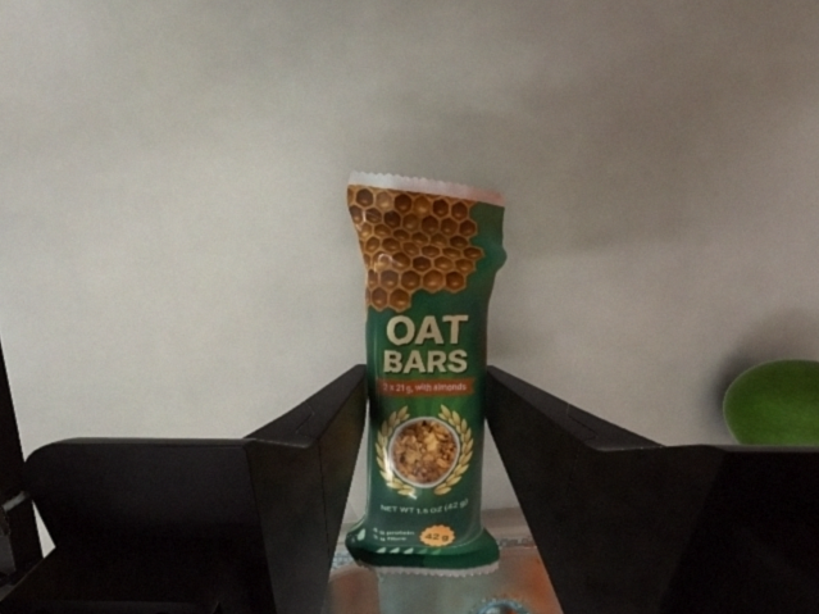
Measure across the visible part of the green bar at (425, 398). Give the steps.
Actual size ≈ 13.8 cm
Opposite edges: (424, 575), (427, 179)
Size in the image = √((427 - 424)² + (575 - 179)²) = 396 px
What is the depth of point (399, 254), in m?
0.092
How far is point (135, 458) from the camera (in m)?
0.036
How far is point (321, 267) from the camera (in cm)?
17.2
